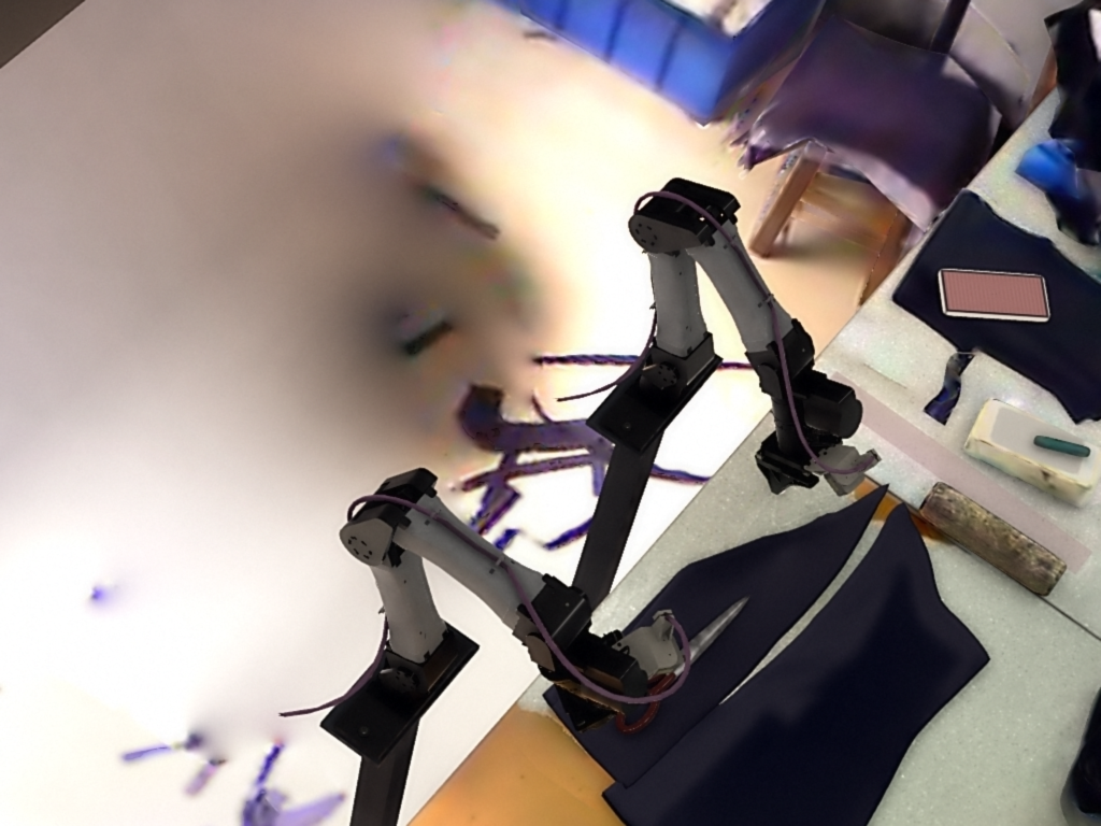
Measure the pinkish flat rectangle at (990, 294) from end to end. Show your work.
Physical size ≈ 17.0 cm
Opposite edges: (940, 291), (1047, 298)
Size in pixels = √((1047 - 940)² + (298 - 291)²) = 107 px
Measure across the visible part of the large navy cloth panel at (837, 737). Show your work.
Physical size ≈ 23.3 cm
Opposite edges: (766, 664), (887, 788)
Size in pixels = √((887 - 766)² + (788 - 664)²) = 173 px
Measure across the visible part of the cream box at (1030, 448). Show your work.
Physical size ≈ 19.6 cm
Opposite edges: (975, 422), (1097, 481)
Size in pixels = √((1097 - 975)² + (481 - 422)²) = 136 px
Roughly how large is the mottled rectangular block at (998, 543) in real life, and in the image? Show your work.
Physical size ≈ 22.1 cm
Opposite edges: (926, 495), (1057, 582)
Size in pixels = √((1057 - 926)² + (582 - 495)²) = 157 px
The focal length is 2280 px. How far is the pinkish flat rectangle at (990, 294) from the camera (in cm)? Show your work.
Distance = focal length · physical size / size in pixels = 2280 · 17.0 / 107 = 362.2 cm
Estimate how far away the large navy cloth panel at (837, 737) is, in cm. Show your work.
Distance = focal length · physical size / size in pixels = 2280 · 23.3 / 173 = 307.1 cm
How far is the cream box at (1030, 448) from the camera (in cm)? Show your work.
Distance = focal length · physical size / size in pixels = 2280 · 19.6 / 136 = 328.6 cm
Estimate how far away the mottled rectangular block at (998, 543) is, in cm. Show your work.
Distance = focal length · physical size / size in pixels = 2280 · 22.1 / 157 = 320.9 cm
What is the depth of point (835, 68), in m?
4.353
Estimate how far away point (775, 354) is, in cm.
305.8
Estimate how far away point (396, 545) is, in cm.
277.1
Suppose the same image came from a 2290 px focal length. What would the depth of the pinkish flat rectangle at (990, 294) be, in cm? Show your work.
Distance = focal length · physical size / size in pixels = 2290 · 17.0 / 107 = 363.8 cm
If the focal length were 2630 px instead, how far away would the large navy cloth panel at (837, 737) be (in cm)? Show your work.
Distance = focal length · physical size / size in pixels = 2630 · 23.3 / 173 = 354.2 cm
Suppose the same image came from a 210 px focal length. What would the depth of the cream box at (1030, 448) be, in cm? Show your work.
Distance = focal length · physical size / size in pixels = 210 · 19.6 / 136 = 30.3 cm
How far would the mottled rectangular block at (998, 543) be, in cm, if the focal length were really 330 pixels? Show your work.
Distance = focal length · physical size / size in pixels = 330 · 22.1 / 157 = 46.5 cm
